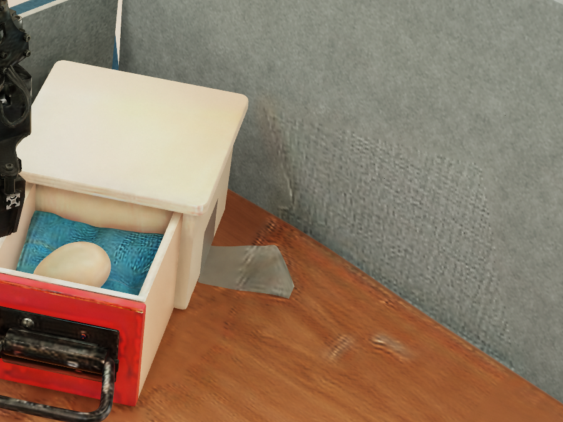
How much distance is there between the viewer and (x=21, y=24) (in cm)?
111.8

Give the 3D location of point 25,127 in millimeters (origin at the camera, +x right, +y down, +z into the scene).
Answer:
(-167, -54, 1148)

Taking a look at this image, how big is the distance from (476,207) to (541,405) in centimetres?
14.7

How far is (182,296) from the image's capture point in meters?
1.275

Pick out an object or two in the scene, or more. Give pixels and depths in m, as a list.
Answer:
- drawer [19, 338]: 1.166 m

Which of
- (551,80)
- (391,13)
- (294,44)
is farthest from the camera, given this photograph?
(294,44)

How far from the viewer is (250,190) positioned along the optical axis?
1411 mm

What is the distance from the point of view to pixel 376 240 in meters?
1.328

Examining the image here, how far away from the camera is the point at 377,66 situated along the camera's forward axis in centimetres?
125.7

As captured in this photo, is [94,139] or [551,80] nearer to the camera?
[551,80]

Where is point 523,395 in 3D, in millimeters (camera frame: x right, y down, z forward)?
(172, 131, 1249)

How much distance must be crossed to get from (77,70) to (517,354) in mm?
396

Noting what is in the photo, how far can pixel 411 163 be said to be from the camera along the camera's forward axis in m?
1.270

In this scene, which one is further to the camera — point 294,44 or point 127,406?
point 294,44

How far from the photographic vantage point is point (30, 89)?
1132mm

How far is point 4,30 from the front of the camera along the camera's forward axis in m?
1.093

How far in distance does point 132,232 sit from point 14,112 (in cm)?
15.9

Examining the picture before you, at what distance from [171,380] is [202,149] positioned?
171mm
